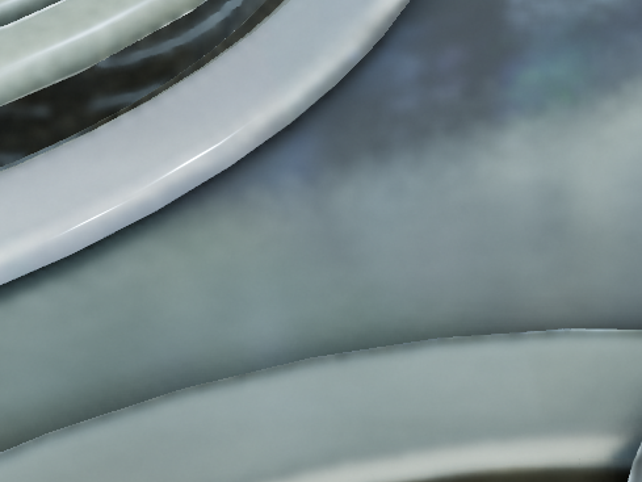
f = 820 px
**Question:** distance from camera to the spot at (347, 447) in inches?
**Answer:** 2.4 inches

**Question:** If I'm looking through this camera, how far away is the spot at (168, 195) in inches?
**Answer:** 3.2 inches

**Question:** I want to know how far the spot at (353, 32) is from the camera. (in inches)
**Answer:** 3.7 inches

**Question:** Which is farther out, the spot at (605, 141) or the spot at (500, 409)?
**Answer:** the spot at (605, 141)

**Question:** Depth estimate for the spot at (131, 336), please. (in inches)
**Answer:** 2.9 inches

